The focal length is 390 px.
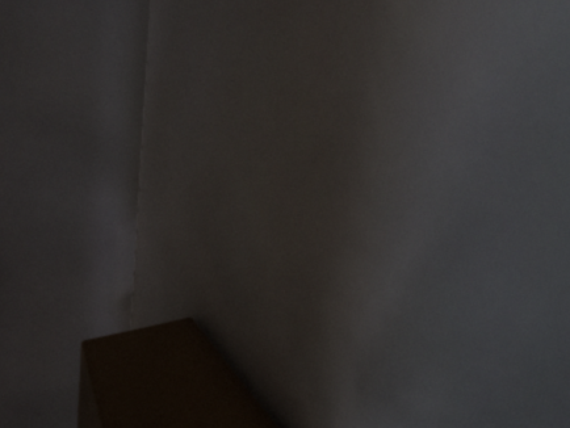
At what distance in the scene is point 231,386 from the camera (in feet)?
0.703

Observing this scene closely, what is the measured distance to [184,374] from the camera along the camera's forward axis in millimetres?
221

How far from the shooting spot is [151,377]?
21.7 centimetres

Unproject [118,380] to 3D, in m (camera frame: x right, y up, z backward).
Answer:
(-0.096, -0.097, -0.212)

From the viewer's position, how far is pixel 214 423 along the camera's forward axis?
18.5cm

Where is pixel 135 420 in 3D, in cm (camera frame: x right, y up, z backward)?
(-7.4, -10.3, -18.3)

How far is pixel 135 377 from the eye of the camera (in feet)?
0.707

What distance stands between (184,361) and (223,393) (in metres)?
0.039

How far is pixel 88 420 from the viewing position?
0.723 ft

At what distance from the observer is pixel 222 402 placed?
0.659ft

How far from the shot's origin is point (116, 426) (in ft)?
0.585

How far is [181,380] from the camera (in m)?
0.216

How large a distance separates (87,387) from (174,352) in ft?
0.175

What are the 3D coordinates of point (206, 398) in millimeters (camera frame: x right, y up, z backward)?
(-44, -101, -203)
